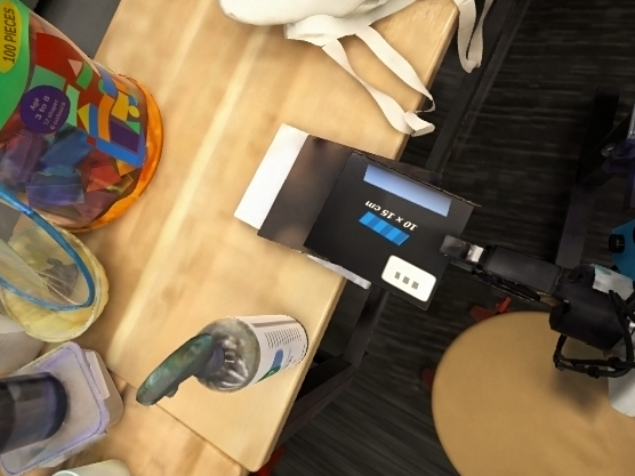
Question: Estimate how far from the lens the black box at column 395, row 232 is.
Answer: about 20.1 in

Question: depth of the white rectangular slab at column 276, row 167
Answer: about 23.3 in

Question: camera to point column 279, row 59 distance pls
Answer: about 25.3 in

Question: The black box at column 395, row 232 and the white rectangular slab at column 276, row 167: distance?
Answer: about 7.6 in

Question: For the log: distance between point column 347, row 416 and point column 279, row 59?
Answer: about 48.8 in

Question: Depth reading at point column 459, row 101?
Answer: about 48.7 in

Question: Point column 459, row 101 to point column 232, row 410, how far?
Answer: about 41.0 in

